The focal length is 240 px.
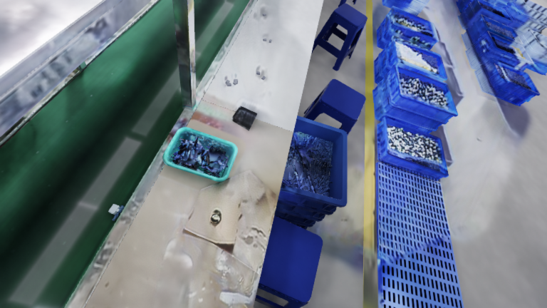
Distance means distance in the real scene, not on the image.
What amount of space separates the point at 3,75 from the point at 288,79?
1.017 metres

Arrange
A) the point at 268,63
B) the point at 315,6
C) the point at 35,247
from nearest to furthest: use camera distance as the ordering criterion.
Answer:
the point at 35,247 < the point at 268,63 < the point at 315,6

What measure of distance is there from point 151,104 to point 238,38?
23.58 inches

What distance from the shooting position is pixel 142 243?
2.193ft

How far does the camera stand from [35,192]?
2.192ft

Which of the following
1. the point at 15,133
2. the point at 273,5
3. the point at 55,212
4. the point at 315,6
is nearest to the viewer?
the point at 55,212

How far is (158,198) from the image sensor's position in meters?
0.739

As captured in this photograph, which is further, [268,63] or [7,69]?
[268,63]

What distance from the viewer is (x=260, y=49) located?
123.5 cm

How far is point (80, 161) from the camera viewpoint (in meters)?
0.739

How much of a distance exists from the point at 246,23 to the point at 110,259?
1251 mm

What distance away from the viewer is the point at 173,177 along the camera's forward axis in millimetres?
784

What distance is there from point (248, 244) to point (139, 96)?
0.688 metres

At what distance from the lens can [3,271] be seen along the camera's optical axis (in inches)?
22.47

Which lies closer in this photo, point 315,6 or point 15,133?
point 15,133

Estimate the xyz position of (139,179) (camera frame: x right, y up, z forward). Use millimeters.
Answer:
(-430, -81, 758)

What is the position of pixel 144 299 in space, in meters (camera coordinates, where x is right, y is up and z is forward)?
(-0.332, -0.374, 0.608)

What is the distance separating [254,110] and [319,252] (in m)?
0.687

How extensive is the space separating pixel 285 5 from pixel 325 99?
2.137ft

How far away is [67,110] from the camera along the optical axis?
2.660ft

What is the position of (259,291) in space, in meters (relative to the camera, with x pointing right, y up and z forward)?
(-0.078, -0.769, 1.329)

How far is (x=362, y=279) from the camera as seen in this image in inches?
59.53

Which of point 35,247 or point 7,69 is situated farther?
point 35,247
